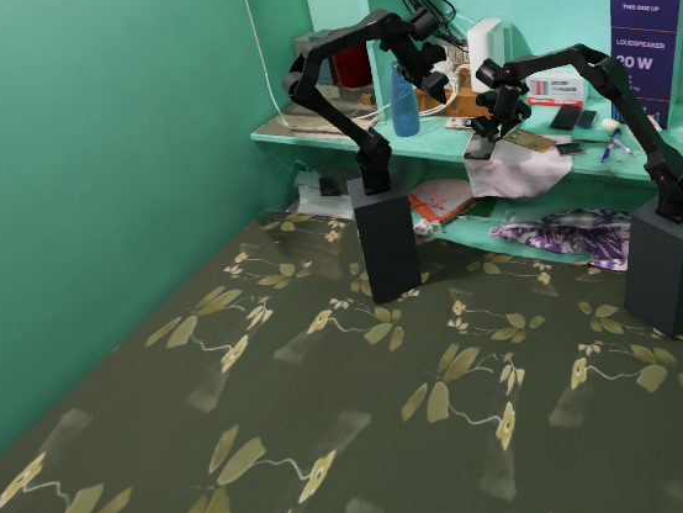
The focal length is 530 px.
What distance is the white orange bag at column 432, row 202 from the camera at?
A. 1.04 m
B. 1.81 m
B. 1.81 m
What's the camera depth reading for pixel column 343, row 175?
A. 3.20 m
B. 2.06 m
B. 2.06 m
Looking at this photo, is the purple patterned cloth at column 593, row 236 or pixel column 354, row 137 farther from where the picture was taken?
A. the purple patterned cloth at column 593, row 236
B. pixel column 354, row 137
A. the purple patterned cloth at column 593, row 236
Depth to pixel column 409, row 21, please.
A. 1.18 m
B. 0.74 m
A. 1.18 m
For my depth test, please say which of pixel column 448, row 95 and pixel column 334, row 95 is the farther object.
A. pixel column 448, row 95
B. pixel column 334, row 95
B. pixel column 334, row 95
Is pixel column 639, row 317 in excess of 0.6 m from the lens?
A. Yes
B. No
A. Yes
